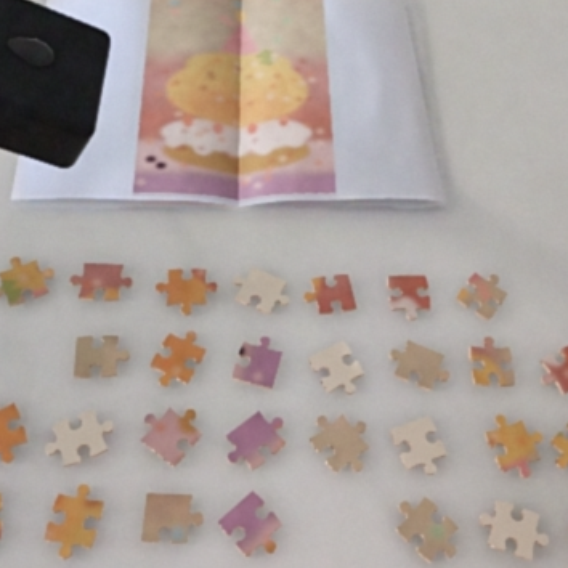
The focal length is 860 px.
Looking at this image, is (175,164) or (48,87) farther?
(175,164)

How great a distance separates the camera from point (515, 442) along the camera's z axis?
1.178ft

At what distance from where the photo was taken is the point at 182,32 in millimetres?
456

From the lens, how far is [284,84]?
0.442m

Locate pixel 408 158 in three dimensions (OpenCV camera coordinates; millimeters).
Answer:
(62, -63, 424)

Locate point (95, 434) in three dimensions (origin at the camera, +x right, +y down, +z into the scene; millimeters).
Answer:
(-75, 59, 351)

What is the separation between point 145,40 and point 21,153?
0.224 meters

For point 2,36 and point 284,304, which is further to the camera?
point 284,304

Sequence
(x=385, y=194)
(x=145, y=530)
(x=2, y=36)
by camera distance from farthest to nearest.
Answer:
1. (x=385, y=194)
2. (x=145, y=530)
3. (x=2, y=36)

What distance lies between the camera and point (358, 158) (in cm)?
42.2

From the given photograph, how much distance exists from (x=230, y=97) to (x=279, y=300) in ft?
0.397

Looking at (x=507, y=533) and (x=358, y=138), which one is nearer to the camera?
(x=507, y=533)

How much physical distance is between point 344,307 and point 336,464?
2.79 inches

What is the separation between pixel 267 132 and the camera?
42.8 centimetres

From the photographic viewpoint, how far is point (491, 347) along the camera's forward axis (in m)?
0.380

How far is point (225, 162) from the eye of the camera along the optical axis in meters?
0.420

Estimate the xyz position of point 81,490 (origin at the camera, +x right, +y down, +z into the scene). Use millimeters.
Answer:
(-77, 78, 340)

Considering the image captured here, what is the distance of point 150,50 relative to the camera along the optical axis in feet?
1.472

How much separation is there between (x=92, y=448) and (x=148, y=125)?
16.2 cm

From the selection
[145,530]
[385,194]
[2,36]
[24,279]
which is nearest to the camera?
[2,36]

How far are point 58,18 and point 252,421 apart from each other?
0.179 metres

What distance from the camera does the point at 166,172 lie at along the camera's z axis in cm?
41.2
